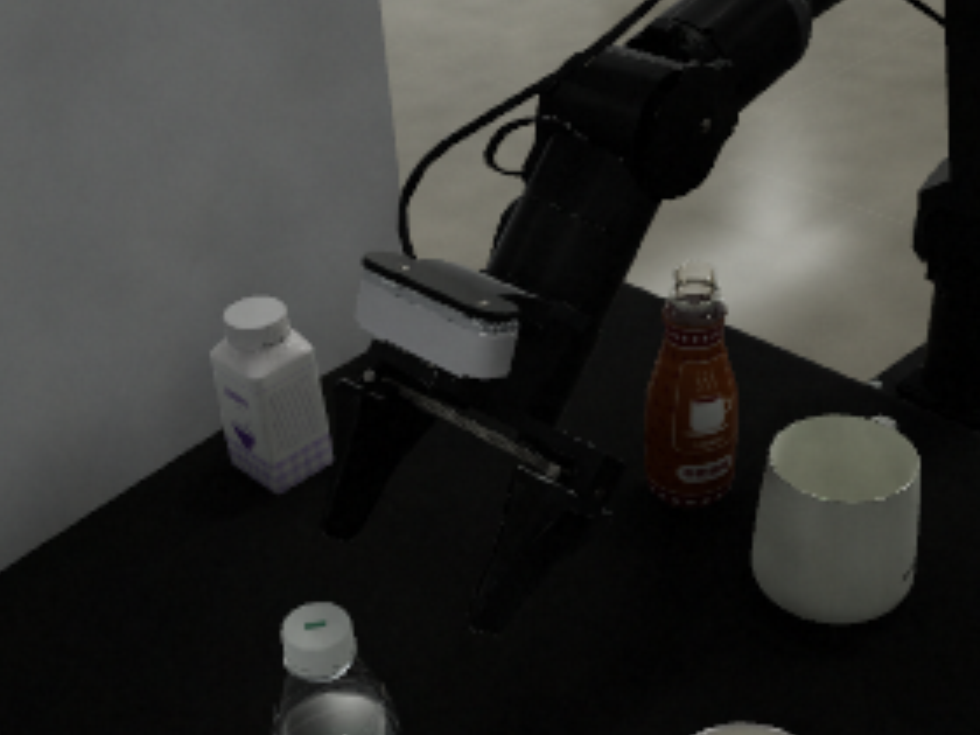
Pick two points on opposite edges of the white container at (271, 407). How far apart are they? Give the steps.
Actual size ≈ 6.8 cm
Edges: (224, 420), (321, 401)
Apparent size = √((321 - 224)² + (420 - 401)²) = 99 px
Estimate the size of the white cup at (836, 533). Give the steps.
Actual size ≈ 12.0 cm
Edges: (836, 417), (836, 622)
Apparent size = 622 - 417 = 205 px
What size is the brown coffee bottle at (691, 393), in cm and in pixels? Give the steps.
Actual size ≈ 16.1 cm
Edges: (691, 259), (691, 507)
Apparent size = 507 - 259 = 248 px
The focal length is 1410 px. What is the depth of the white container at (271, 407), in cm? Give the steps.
Distance from the camera = focal length × actual size / apparent size = 1410 × 6.8 / 99 = 96.8 cm
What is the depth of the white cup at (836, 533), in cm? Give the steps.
Distance from the camera = focal length × actual size / apparent size = 1410 × 12.0 / 205 = 82.5 cm
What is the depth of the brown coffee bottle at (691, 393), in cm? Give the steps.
Distance from the camera = focal length × actual size / apparent size = 1410 × 16.1 / 248 = 91.5 cm
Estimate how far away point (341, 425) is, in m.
0.654
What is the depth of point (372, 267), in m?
0.574
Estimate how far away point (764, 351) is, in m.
1.049
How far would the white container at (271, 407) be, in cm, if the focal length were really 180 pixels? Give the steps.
Distance from the camera = focal length × actual size / apparent size = 180 × 6.8 / 99 = 12.4 cm
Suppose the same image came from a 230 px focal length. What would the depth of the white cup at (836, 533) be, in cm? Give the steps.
Distance from the camera = focal length × actual size / apparent size = 230 × 12.0 / 205 = 13.5 cm
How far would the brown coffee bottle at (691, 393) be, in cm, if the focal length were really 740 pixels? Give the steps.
Distance from the camera = focal length × actual size / apparent size = 740 × 16.1 / 248 = 48.0 cm
